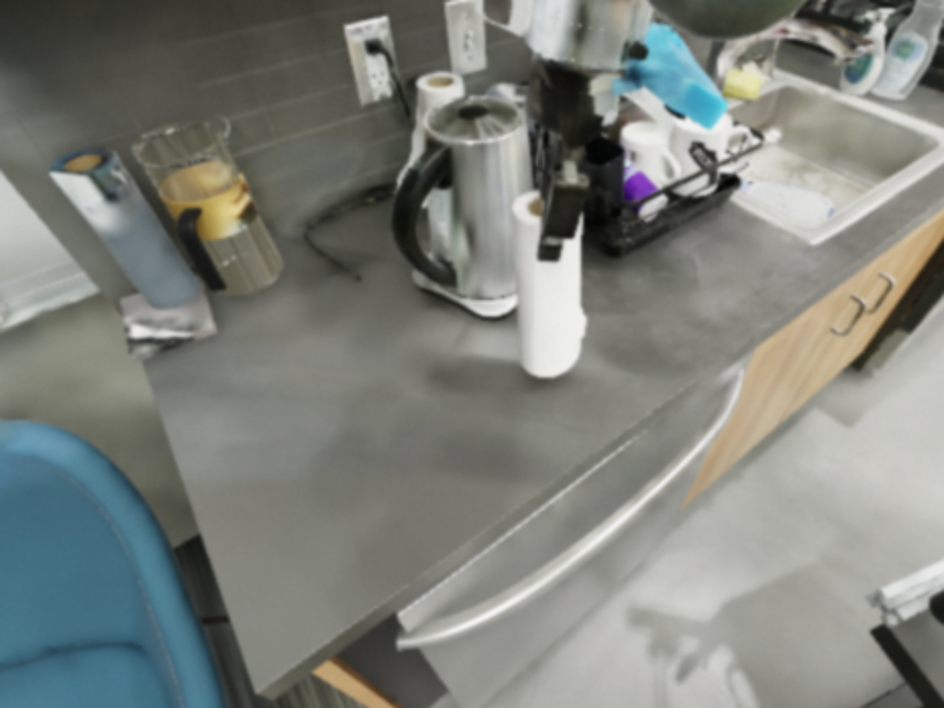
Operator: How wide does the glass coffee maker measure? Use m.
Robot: 0.104 m
